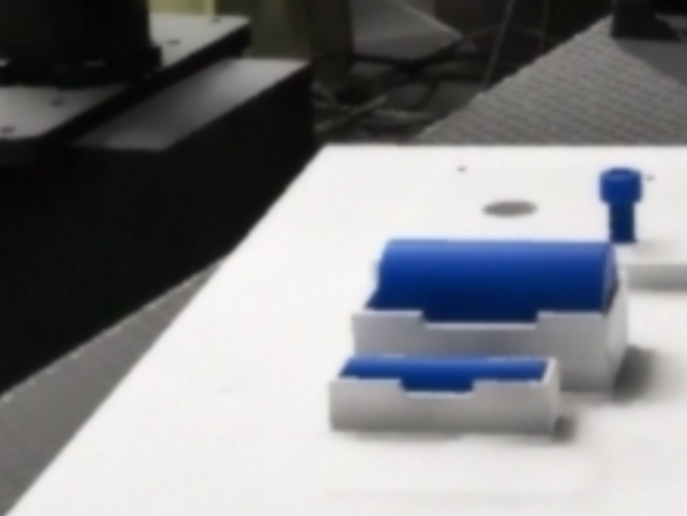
- The spot at 324,449 and the spot at 184,321: which one is nearer to the camera?
- the spot at 324,449
- The spot at 598,271 and the spot at 169,132: which one is nearer to the camera?
- the spot at 598,271
- The spot at 203,153 and the large blue cylinder at 489,290: which one is nearer to the camera?
- the large blue cylinder at 489,290
- Depth to the spot at 119,424, please.
- roughly 70.6 cm
- The large blue cylinder at 489,290 is how far from the spot at 554,287?
- roughly 1.7 cm
- Please tell me the depth of the spot at 554,287 as seen from the camera.
- roughly 70.9 cm
